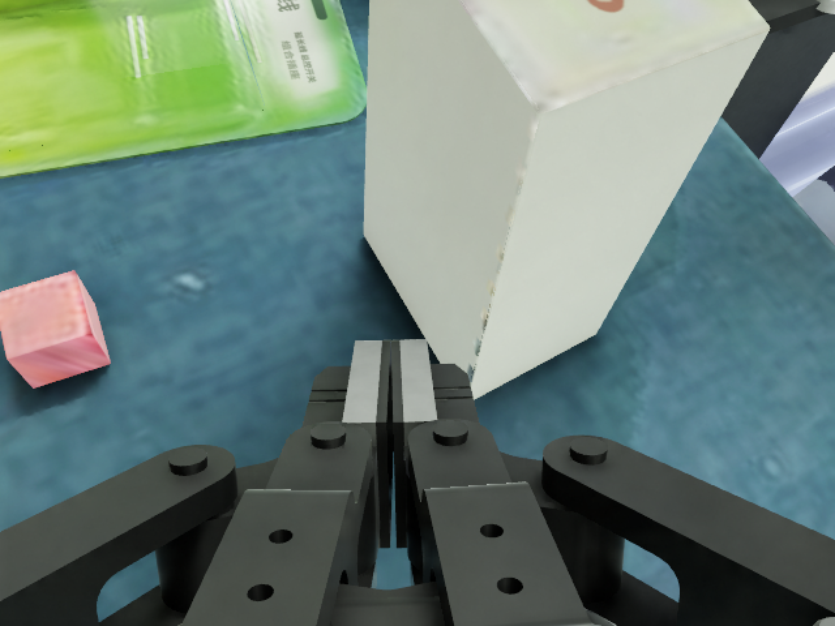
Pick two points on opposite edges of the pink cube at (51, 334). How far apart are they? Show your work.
Real span: about 4.7 cm
Edges: (36, 281), (64, 378)
Span in the image = sqrt((64 - 36)^2 + (378 - 281)^2) = 101 px
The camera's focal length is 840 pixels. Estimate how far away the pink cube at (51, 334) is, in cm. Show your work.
Depth = focal length * real span / span in the image = 840 * 4.7 / 101 = 39.1 cm
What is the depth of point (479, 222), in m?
0.29
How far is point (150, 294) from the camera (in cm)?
41.8
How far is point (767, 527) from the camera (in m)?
0.10
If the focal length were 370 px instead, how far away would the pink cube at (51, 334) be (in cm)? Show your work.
Depth = focal length * real span / span in the image = 370 * 4.7 / 101 = 17.2 cm
